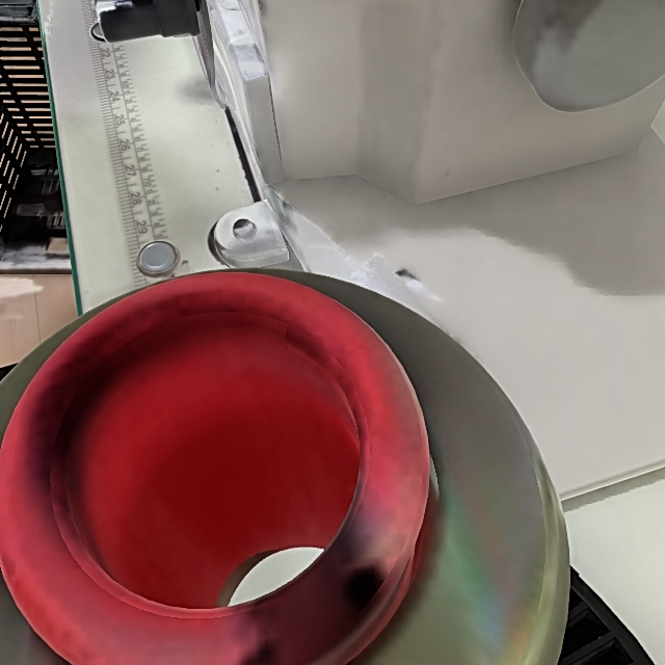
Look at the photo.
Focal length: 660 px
Not the pixel distance, the real one: how far is point (659, 361) from point (540, 382)? Reply in plain English.
The distance from point (659, 361) to point (540, 382) is 67 mm.
Measure how far point (361, 149) and point (619, 400) are from each other. Reply in plain English.
The distance separating point (361, 149) and point (619, 400) is roughly 206 mm.
i need the depth for point (366, 142)
Reply in plain English.
The depth of point (366, 142) is 393 mm.
Between point (619, 400) and point (575, 211), what's closest to the camera? Reply in plain English.
Of point (619, 400) and point (575, 211), the one in front from the camera's view is point (619, 400).
Measure how far point (366, 142) and point (575, 211) are from each other. Reply in plain English.
The Euclidean distance from point (366, 142) to point (575, 211) measures 136 mm.
Is point (235, 216) more remote from the camera than point (540, 382)?
yes
What's the z-distance of point (659, 361) from the camera? Reply in plain English.
The scene depth at point (659, 361) is 356 mm.
